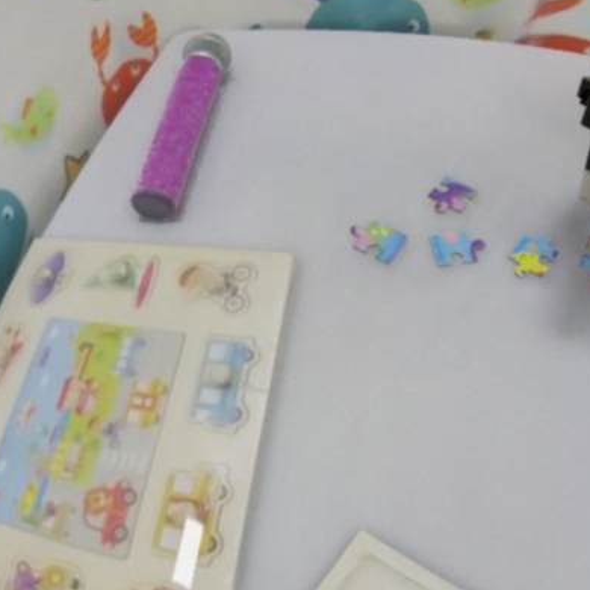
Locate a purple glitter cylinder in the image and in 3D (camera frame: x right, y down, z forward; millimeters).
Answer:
(186, 94), at (-95, -175, 450)

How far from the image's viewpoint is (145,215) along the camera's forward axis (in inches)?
16.40

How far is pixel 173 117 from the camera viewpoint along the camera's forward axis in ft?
1.42

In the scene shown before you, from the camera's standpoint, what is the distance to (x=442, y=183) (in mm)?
416

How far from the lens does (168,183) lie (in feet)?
1.31

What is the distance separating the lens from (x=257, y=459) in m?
0.30

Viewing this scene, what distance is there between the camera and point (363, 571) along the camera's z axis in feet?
0.85

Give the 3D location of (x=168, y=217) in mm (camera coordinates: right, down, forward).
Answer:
(-99, -61, 415)

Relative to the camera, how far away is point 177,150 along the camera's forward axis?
41.6cm

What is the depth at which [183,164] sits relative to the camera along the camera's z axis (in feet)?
1.37

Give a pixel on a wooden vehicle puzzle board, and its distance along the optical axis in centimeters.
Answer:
(76, 521), 27.0 centimeters

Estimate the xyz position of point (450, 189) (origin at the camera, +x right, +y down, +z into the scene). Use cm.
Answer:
(12.2, -8.2, 41.1)
